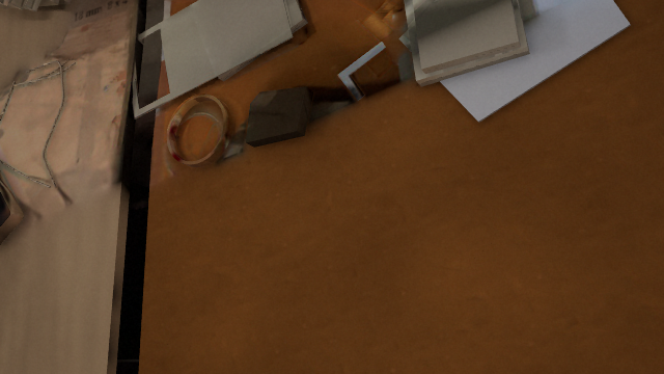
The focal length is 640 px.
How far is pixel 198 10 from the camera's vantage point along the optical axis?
81.6 cm

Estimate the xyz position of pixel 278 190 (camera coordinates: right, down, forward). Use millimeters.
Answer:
(-60, 4, 713)

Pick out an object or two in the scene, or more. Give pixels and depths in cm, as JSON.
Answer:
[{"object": "dark flat block", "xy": [273, 123], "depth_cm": 71.5}, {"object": "tape roll", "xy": [178, 114], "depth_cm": 79.5}, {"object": "white paper sheet", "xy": [552, 46], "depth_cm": 60.8}, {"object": "flat board", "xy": [206, 36], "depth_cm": 79.9}]

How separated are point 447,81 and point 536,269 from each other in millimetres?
207

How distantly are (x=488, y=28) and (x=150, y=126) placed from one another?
5.190ft

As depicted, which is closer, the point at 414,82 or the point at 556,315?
the point at 556,315

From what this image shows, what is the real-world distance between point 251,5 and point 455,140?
12.48 inches

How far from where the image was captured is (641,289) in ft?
1.74

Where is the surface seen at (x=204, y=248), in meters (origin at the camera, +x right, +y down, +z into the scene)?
(-0.147, 0.072, 0.740)

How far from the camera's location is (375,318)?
62.8 centimetres

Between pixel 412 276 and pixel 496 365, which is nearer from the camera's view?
pixel 496 365

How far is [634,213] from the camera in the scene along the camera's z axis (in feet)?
1.79

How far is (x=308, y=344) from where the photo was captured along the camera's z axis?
65.3 centimetres

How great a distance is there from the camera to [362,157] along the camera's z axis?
676mm

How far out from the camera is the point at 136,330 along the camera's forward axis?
1.85m

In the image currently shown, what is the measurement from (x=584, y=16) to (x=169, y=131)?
19.14 inches

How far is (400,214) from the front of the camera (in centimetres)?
64.1
